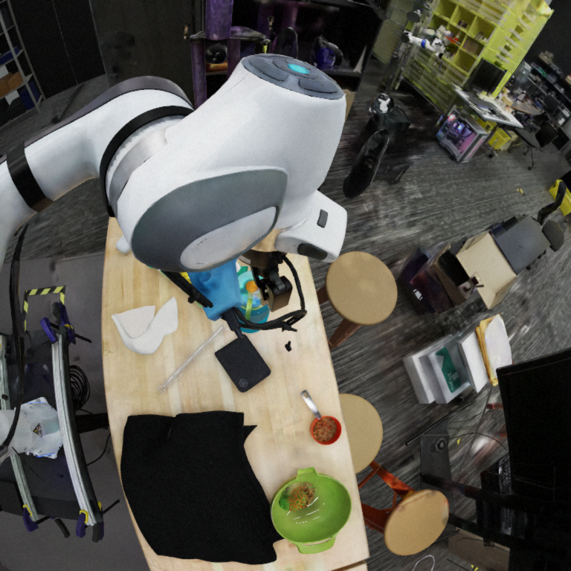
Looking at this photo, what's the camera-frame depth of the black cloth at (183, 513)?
48.4 cm.
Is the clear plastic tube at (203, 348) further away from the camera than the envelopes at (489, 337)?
No.
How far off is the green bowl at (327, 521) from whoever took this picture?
50.4 cm.
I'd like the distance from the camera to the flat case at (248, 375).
63.8 cm.
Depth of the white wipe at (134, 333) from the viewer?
64.3 cm.
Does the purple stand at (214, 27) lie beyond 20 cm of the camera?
Yes.
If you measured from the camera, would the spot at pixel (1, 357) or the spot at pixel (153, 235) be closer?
The spot at pixel (153, 235).
